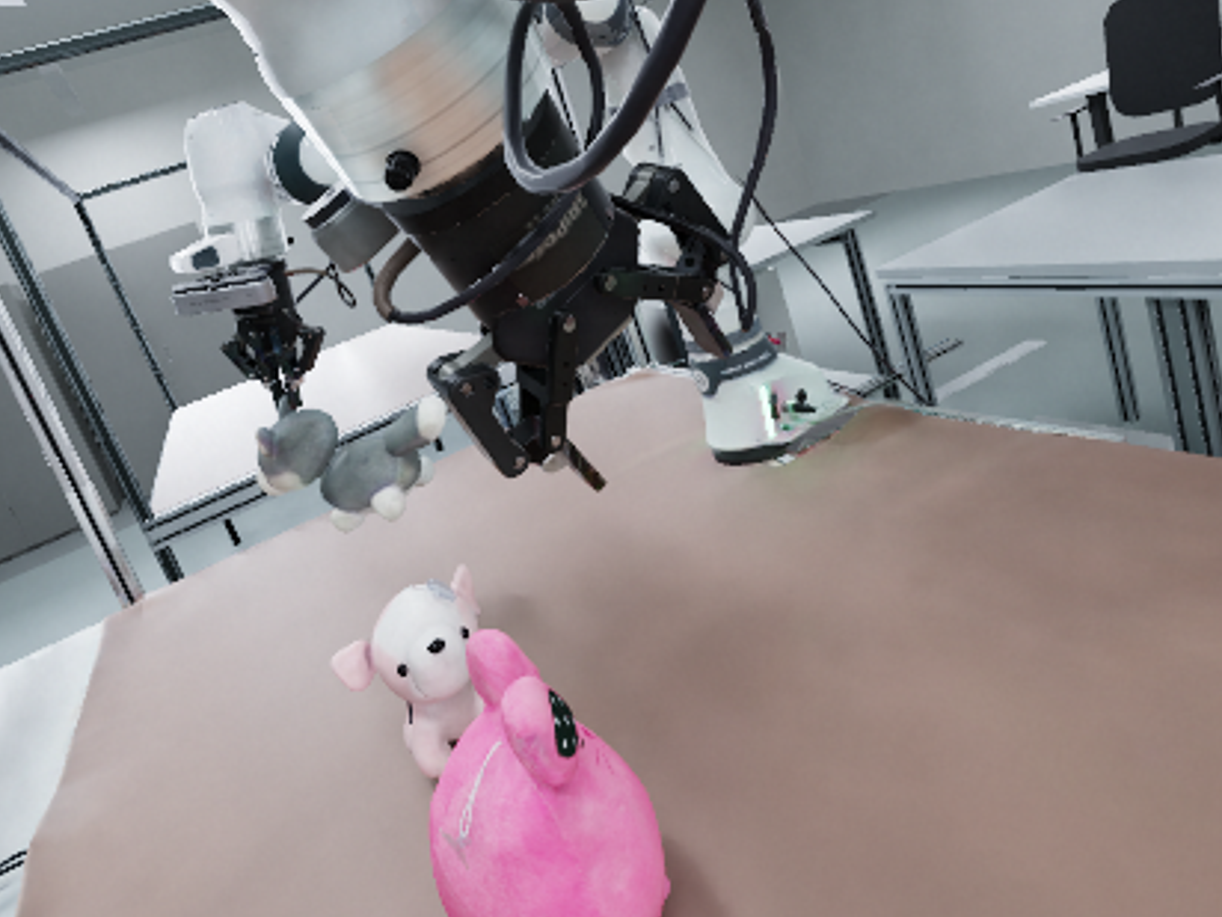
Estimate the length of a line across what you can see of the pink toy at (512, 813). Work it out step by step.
Real span ≈ 14.6 cm
Opposite edges: (430, 830), (643, 787)
Apparent span = √((643 − 430)² + (830 − 787)²) = 217 px
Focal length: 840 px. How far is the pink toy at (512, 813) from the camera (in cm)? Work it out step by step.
Distance from the camera = focal length × real span / apparent span = 840 × 14.6 / 217 = 56.5 cm
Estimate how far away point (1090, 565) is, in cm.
76.0
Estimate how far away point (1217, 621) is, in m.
0.647
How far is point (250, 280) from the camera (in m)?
0.917
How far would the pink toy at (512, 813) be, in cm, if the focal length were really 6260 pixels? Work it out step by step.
Distance from the camera = focal length × real span / apparent span = 6260 × 14.6 / 217 = 421.2 cm
